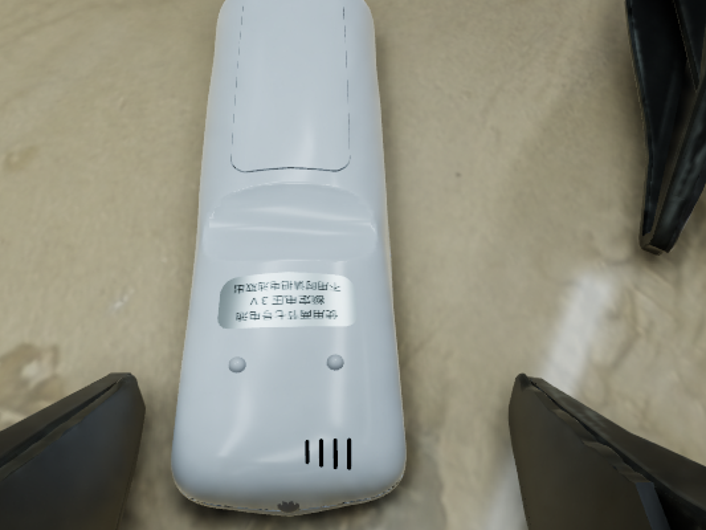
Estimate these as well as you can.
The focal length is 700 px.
- From where the camera stands, is the white battery cover at (293, 76) or the white remote control at (248, 436) closer?
- the white remote control
- I want to know how far the surface at (616, 294) is from the camera. Use cm.
- roughly 16.8 cm
- Is the surface at (541, 221) nearer than 30 cm to the camera or not?
- yes
